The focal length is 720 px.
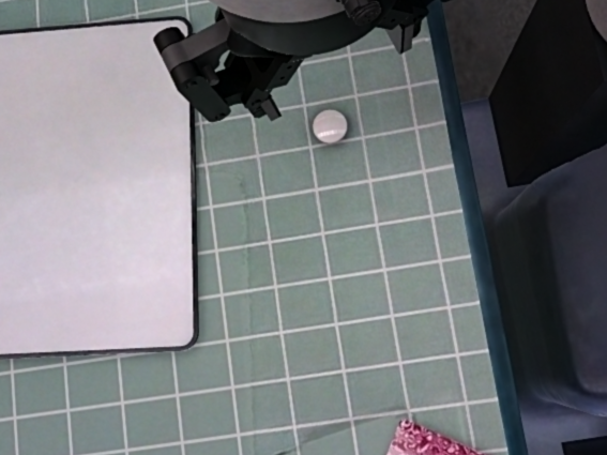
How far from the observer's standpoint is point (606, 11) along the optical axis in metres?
0.600

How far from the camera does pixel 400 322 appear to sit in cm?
59.5

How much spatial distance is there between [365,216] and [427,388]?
0.492 feet

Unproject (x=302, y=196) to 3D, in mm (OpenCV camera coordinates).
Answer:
(-1, -27, 619)

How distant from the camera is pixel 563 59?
0.707 meters

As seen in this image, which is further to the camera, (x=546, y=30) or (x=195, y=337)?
(x=546, y=30)

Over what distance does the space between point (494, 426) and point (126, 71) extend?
17.29 inches

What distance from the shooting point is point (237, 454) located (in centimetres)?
59.0

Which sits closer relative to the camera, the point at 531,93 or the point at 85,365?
the point at 85,365

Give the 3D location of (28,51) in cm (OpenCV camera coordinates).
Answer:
(-25.2, -16.1, 65.9)

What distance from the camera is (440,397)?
0.583 meters

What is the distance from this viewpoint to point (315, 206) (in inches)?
24.28

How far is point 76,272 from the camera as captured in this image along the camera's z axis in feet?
2.041

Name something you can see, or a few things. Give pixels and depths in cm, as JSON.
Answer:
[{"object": "whiteboard", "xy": [66, 143], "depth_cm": 64.2}]

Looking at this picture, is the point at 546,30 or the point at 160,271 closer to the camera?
the point at 160,271

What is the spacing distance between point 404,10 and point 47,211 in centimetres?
42.6

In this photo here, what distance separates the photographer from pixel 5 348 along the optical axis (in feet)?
2.024

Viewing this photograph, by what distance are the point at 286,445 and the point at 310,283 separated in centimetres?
13.4
